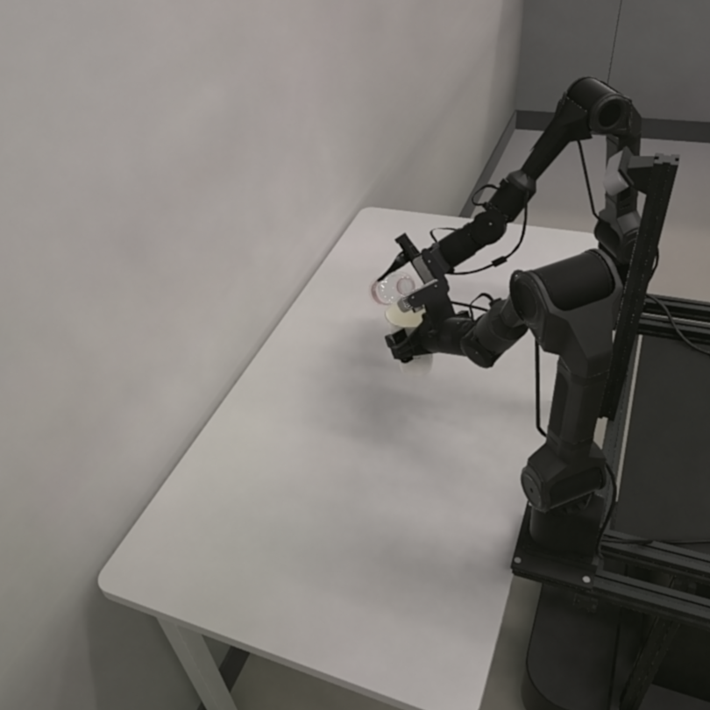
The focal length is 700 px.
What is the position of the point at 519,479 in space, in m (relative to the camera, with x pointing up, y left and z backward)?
(-0.204, -0.269, -1.146)

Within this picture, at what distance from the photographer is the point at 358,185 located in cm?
186.5

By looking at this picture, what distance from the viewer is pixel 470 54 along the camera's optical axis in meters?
2.698

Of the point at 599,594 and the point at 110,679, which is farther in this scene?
the point at 110,679

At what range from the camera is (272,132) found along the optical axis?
137.8 cm

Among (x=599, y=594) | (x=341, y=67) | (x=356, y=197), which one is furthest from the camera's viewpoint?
(x=356, y=197)

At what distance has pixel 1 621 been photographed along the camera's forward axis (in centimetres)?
92.1

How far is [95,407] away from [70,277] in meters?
0.205

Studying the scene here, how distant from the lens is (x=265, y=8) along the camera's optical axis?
1.272 m

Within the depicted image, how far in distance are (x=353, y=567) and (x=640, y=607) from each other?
0.404m

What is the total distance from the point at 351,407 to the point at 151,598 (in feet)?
1.594

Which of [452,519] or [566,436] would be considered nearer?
[566,436]

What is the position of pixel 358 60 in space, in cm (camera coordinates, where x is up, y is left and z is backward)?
(71.2, -0.8, -171.3)

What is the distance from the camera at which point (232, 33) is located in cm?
119.1

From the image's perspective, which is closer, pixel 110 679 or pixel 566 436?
pixel 566 436

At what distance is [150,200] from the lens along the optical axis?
1062 mm

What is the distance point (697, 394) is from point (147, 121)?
3.372 ft

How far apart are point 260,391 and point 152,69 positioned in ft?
1.967

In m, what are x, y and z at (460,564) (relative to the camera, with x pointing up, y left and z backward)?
(-0.313, -0.157, -1.035)

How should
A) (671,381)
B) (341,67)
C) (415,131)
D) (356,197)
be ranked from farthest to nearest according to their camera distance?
1. (415,131)
2. (356,197)
3. (341,67)
4. (671,381)

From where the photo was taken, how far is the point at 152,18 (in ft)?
3.274

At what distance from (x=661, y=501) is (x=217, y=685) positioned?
35.10 inches

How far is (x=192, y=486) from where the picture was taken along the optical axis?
1185mm
